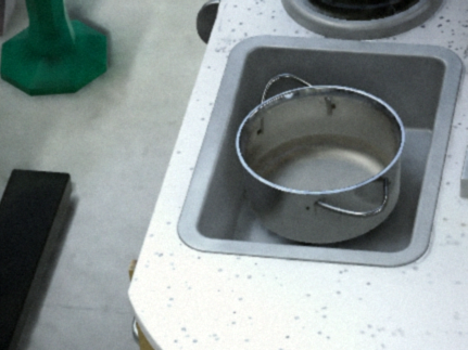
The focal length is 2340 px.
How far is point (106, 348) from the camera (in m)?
2.441
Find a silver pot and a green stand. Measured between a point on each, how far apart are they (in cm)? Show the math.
Silver pot: pixel (334, 178), depth ~ 185.1 cm
Green stand: pixel (30, 62), depth ~ 277.2 cm
Difference across the image ~ 31.1 cm
Depth difference = 277.2 - 185.1 = 92.1 cm
Distance = sqrt(difference across the image**2 + depth difference**2) = sqrt(31.1**2 + 92.1**2) = 97.2 cm
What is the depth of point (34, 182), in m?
2.593
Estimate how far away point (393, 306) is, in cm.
164.8
